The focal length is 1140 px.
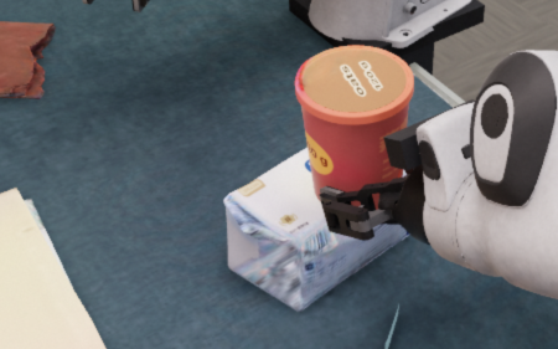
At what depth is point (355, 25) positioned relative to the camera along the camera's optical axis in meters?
1.448

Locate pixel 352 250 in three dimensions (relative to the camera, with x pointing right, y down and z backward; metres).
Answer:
(0.074, 0.076, -1.144)

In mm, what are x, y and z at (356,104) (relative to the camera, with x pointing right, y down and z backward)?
(67, -60, -979)

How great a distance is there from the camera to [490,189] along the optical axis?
2.656ft

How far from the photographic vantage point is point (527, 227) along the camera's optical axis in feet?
2.587

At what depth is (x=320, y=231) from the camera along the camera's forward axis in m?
1.101

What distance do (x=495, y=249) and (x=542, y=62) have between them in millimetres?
140

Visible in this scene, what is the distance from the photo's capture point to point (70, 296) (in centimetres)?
115.3

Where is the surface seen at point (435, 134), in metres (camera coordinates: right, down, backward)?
(0.120, -0.030, -0.870)

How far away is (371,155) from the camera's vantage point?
1005 millimetres

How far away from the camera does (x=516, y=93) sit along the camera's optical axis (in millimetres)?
780

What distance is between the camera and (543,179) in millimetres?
779

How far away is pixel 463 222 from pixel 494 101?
0.105 meters

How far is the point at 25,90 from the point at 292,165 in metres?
0.422

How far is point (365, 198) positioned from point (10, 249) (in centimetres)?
41.1

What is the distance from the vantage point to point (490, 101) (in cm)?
80.6
